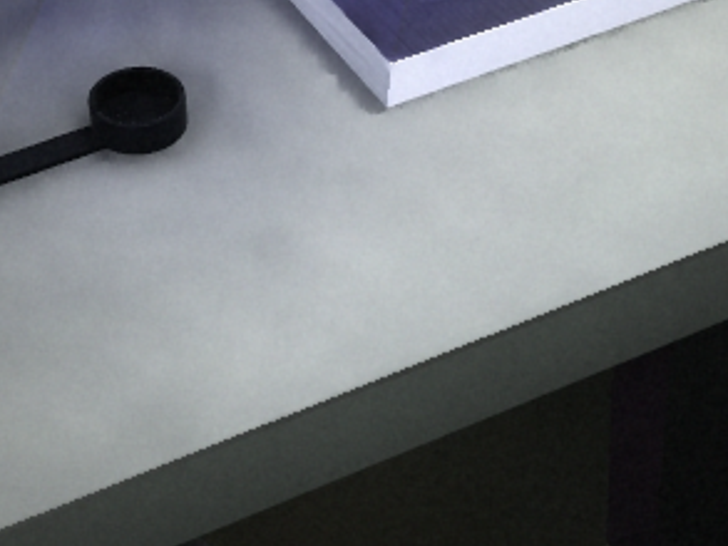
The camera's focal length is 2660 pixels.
The spot at (284, 172) has a depth from the camera of 60.9 cm.
In this image, the depth of the spot at (38, 316) is roughly 57.5 cm.
Measured from the camera, the spot at (441, 182) is 60.5 cm away.
In camera coordinates, the spot at (493, 351) has a depth of 57.0 cm.
The depth of the spot at (381, 187) is 60.5 cm.
A straight line from the spot at (441, 182) to the spot at (284, 172) would be 3.6 cm long.
